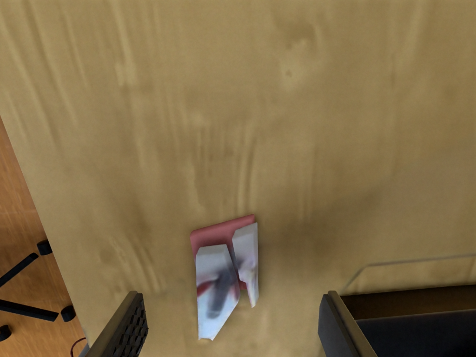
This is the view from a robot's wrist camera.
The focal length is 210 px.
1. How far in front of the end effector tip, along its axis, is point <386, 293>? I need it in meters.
0.027
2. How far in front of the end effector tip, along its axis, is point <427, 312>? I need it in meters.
0.012
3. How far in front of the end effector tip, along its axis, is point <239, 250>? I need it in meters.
0.020
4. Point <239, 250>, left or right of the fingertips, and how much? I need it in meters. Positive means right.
+0.003
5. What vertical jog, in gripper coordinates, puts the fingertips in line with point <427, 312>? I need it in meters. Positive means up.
-0.014
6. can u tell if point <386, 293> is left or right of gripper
right
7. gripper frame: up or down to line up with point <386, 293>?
down
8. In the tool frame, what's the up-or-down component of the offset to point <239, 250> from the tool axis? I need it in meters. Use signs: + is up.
+0.020
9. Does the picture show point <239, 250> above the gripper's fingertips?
yes
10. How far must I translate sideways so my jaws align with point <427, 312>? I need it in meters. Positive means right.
+0.107
